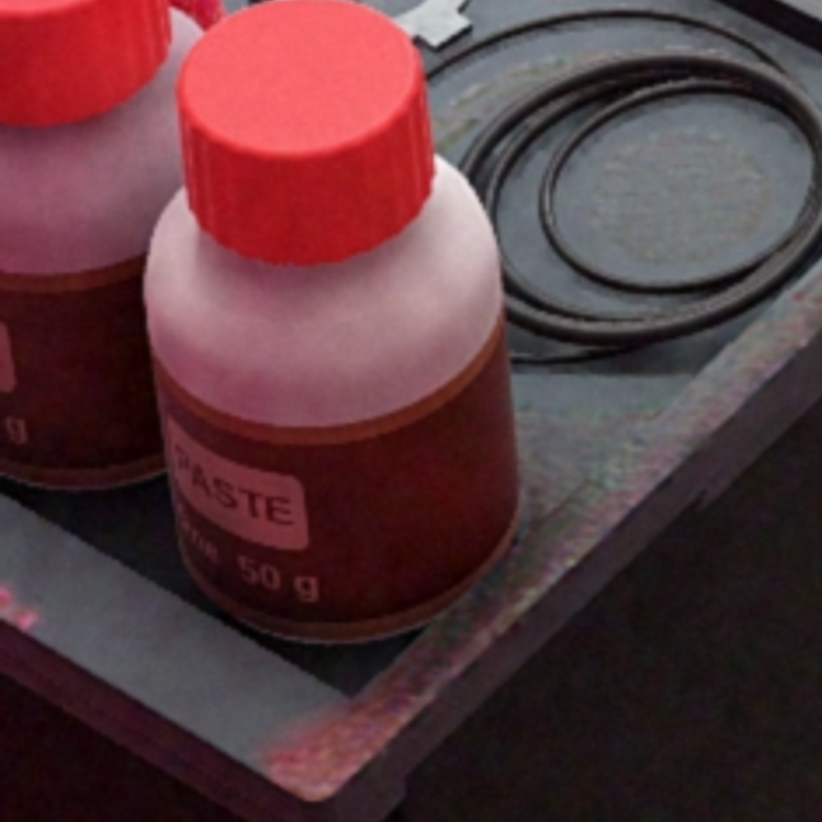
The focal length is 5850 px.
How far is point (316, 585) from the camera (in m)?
0.657
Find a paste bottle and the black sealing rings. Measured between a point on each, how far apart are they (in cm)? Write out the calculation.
Paste bottle: at (404, 407), depth ≈ 64.2 cm
Black sealing rings: at (680, 320), depth ≈ 69.5 cm
Difference across the image ≈ 2.8 cm
Depth difference = 69.5 - 64.2 = 5.3 cm
Straight-line distance = √(difference across the image² + depth difference²) = √(2.8² + 5.3²) = 6.0 cm
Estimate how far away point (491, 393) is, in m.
0.655
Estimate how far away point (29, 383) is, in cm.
67.0
